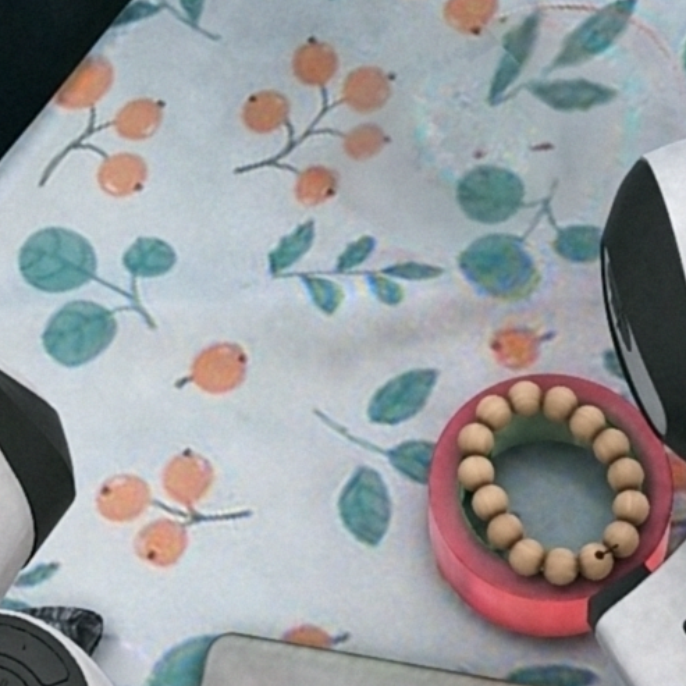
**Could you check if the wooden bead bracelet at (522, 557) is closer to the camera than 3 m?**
Yes.

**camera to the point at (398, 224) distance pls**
1.74 m.

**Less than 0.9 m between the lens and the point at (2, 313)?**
No.

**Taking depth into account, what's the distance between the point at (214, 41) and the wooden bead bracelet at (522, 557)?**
0.30 m.

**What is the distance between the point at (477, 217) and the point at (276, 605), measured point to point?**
0.20 m.

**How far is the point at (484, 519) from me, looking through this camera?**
1.64 m.

